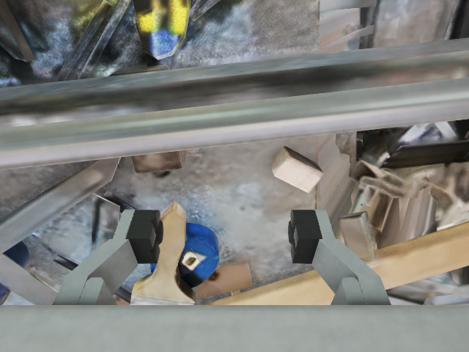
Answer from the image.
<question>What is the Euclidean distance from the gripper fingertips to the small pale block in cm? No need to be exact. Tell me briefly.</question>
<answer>Roughly 14 cm.</answer>
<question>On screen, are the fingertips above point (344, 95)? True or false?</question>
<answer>False.</answer>
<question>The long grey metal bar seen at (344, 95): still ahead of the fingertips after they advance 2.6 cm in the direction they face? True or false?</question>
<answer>True.</answer>
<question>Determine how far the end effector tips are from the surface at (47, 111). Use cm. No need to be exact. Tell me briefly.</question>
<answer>Roughly 12 cm.</answer>
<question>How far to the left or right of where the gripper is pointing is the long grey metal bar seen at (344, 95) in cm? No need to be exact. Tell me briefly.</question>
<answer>From here, 6 cm right.</answer>
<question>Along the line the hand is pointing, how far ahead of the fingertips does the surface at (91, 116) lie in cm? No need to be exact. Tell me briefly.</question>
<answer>6 cm from the fingertips.</answer>
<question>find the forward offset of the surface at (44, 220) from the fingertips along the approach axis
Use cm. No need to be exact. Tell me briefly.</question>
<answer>About 9 cm.</answer>
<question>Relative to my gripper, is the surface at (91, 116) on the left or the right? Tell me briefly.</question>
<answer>Confirmed: left.</answer>
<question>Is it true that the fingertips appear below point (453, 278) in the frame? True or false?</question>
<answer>False.</answer>
